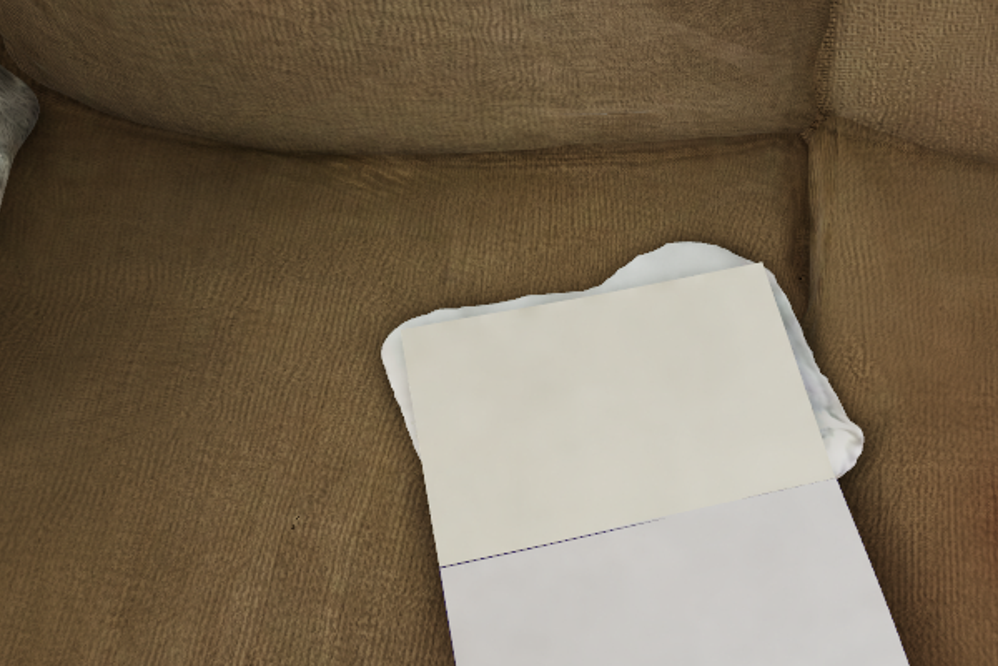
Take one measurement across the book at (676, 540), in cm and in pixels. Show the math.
Actual size ≈ 22.6 cm
Edges: (442, 584), (847, 509)
Apparent size = √((847 − 442)² + (584 − 509)²) = 412 px
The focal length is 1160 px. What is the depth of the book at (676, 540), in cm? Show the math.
Depth = focal length × actual size ÷ apparent size = 1160 × 22.6 ÷ 412 = 63.6 cm
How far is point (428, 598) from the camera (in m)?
0.645
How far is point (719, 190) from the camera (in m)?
0.767
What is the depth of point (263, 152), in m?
0.755
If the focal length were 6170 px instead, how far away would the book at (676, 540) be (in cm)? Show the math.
Depth = focal length × actual size ÷ apparent size = 6170 × 22.6 ÷ 412 = 338.5 cm
